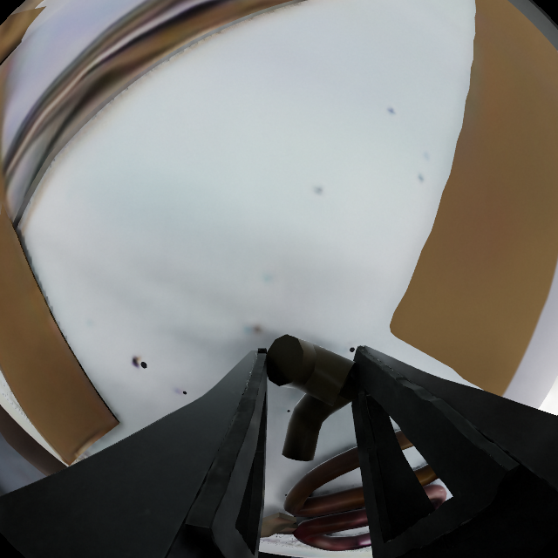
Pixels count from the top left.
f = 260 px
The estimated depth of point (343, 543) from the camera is 11 cm.
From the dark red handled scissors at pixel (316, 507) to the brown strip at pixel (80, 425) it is 14 cm.
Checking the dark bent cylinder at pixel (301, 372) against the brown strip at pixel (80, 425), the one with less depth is the dark bent cylinder.
